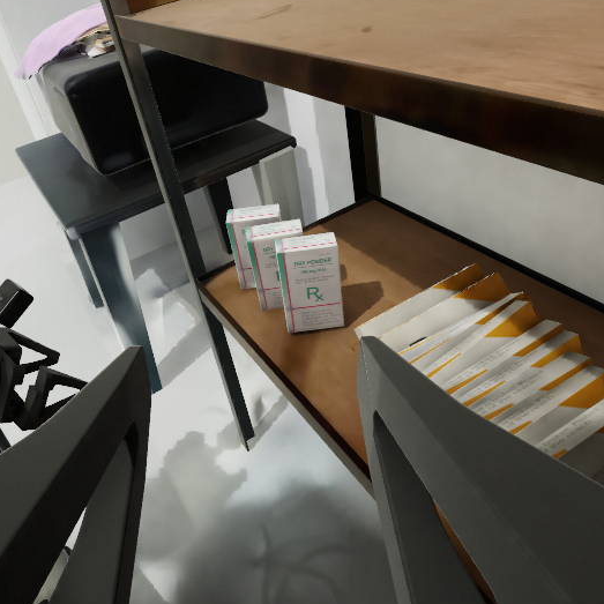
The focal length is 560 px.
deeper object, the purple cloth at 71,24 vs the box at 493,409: The purple cloth.
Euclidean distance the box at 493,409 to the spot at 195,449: 68.3 centimetres.
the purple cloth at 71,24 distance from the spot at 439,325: 84.3 centimetres.
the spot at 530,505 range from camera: 6.0 centimetres.
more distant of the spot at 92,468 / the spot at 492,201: The spot at 492,201.
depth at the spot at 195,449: 102.2 centimetres.
